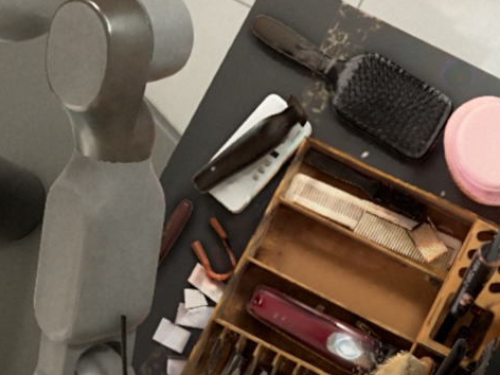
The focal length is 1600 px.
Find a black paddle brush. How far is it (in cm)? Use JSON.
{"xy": [395, 99], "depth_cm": 191.2}
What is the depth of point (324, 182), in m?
1.91
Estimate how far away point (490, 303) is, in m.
1.78
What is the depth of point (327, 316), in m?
1.85
